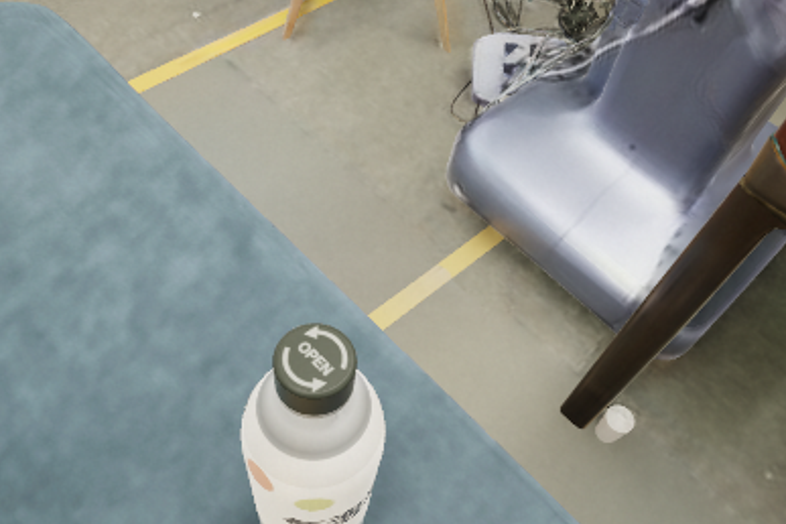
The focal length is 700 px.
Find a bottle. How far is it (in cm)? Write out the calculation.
Location: (332, 466)
Endpoints: (246, 465), (377, 465)
Span in the image = 377 - 246 = 131 px
True span ≈ 5.5 cm
Distance from the camera = focal length · true span / span in the image = 700 · 5.5 / 131 = 29.4 cm
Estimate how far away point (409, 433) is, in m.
0.456
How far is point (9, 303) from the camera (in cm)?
47.3
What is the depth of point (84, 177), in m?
0.533
